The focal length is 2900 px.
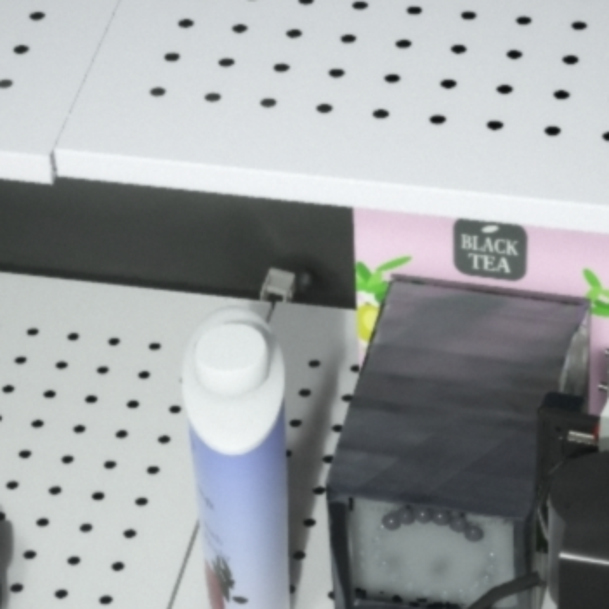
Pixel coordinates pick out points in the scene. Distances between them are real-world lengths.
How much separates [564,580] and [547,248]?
373mm

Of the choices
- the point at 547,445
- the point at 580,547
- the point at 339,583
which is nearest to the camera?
the point at 580,547

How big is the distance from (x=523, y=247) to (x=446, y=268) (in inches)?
1.98

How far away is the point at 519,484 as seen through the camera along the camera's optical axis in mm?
1539

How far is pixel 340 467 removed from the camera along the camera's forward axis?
61.24 inches

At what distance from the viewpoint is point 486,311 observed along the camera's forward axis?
163.8 cm

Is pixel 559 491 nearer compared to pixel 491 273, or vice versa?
pixel 559 491

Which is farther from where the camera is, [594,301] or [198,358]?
[594,301]

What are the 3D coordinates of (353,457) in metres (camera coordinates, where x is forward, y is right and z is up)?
(1.561, 0.026, -0.082)

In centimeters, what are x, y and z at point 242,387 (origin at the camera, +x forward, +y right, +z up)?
(148.0, -3.2, -4.2)

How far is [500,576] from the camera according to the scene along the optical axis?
1581mm

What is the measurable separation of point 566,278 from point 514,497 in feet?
0.521

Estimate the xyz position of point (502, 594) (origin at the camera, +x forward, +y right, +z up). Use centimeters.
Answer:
(131.8, 9.0, -13.2)

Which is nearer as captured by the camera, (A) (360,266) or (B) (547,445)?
(B) (547,445)

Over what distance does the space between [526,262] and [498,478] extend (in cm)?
14.8

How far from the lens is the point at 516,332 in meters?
1.624

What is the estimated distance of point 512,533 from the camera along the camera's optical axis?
5.101ft

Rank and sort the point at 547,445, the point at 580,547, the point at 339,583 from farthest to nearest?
the point at 339,583, the point at 547,445, the point at 580,547

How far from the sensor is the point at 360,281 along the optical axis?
1676 mm

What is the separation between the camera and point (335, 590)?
1608mm

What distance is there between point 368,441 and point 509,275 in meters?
0.143

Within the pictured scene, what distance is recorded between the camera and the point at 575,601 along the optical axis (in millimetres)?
1288

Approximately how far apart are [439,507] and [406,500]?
0.018 metres
